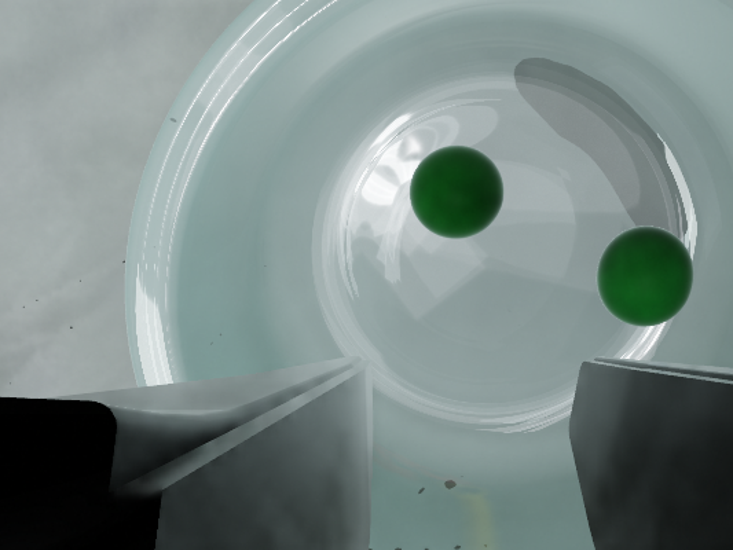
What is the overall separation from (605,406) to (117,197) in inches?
4.13

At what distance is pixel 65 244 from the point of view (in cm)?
15.3

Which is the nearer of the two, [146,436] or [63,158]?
[146,436]

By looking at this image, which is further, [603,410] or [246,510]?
[603,410]

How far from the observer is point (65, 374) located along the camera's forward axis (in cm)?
15.9

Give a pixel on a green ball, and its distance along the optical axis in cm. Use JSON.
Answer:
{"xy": [629, 286], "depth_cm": 12.8}

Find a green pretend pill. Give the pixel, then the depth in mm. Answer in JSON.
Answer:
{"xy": [473, 186], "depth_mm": 125}

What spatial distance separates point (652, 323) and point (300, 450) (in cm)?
10.9

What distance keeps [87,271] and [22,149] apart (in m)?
0.025

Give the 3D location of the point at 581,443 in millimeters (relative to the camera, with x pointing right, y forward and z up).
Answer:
(23, 87, -18)

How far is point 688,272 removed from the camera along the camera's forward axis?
0.129 meters

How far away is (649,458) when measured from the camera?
64 millimetres

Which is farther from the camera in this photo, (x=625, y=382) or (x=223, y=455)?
(x=625, y=382)

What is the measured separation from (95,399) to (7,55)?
132 millimetres

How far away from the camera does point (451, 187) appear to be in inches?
4.94

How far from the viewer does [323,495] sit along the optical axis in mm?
44

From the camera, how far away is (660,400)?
6.2 cm

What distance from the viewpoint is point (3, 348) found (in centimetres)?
15.9

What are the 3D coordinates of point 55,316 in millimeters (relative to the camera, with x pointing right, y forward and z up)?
(-60, 157, -8)
